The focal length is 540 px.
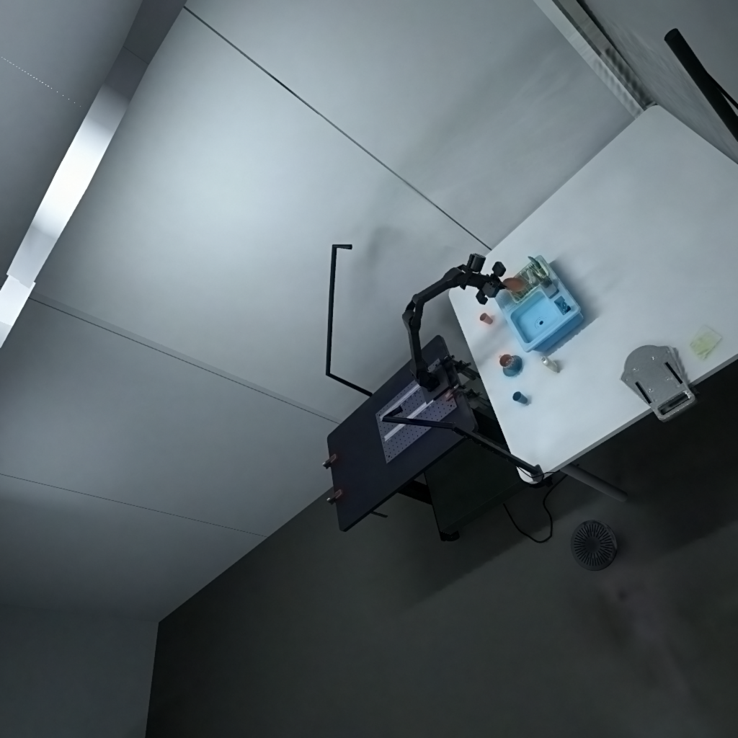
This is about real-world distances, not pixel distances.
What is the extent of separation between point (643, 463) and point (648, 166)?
1.259 meters

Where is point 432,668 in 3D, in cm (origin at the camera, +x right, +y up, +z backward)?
(32.9, -156.1, -281.2)

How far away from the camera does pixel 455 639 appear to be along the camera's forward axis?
9.093ft

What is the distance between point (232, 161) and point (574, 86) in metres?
1.430

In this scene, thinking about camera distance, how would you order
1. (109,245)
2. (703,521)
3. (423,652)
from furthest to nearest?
(423,652) → (109,245) → (703,521)

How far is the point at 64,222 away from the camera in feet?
5.205

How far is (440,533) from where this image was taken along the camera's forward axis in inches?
117.18

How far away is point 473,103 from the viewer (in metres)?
2.186

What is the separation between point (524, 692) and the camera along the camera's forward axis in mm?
2401

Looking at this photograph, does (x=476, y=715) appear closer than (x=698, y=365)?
No

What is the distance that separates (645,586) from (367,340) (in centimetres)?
176.3

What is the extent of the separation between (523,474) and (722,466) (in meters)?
0.825

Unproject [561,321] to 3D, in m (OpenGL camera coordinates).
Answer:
(0.744, 0.186, -2.090)

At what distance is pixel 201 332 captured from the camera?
111.64 inches

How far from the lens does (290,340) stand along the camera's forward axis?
2967 millimetres

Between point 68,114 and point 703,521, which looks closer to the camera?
point 68,114

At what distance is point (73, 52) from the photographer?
6.107 ft

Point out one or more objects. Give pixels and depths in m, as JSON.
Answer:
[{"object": "yellow green square sheet", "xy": [700, 340], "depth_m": 1.747}, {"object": "blue toy sink", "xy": [545, 302], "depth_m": 2.265}, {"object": "gray mounting plate", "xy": [656, 363], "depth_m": 1.811}]
